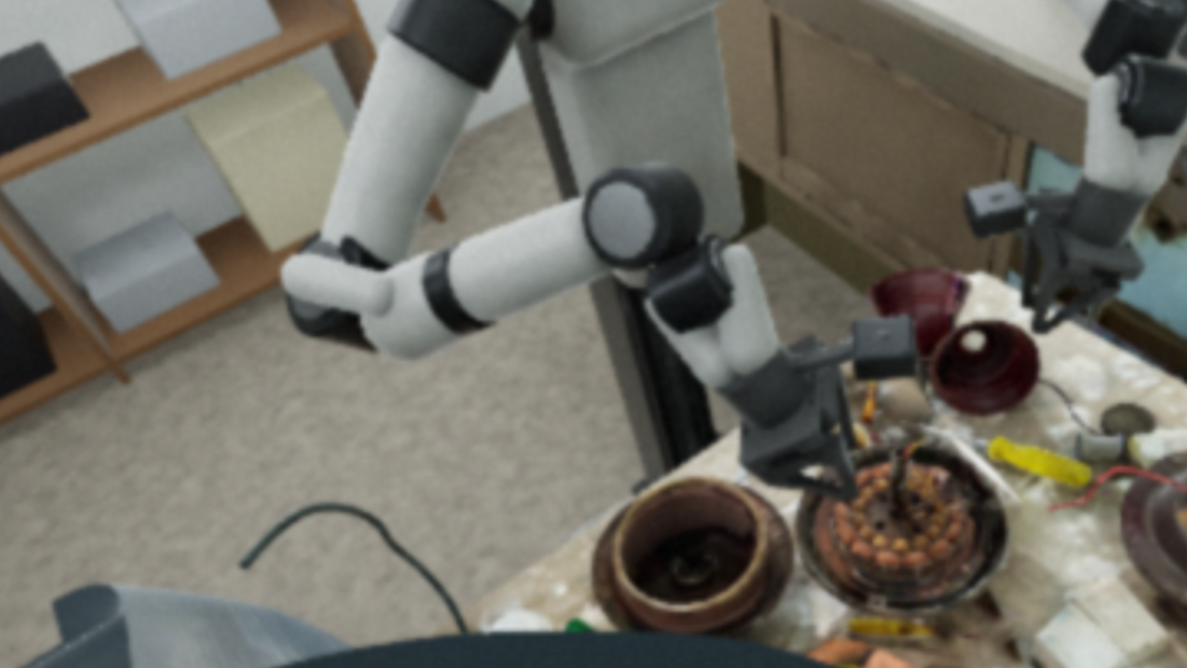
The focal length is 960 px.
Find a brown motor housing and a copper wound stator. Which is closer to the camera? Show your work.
Brown motor housing: pixel (662, 540), depth ≈ 98.0 cm
Copper wound stator: pixel (891, 514), depth ≈ 88.8 cm
Compare the depths: 88.8 < 98.0
Answer: copper wound stator
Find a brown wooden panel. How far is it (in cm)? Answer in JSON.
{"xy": [877, 167], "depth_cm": 149.9}
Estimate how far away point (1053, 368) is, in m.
1.06
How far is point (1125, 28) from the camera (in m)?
0.73
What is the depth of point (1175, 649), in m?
0.83
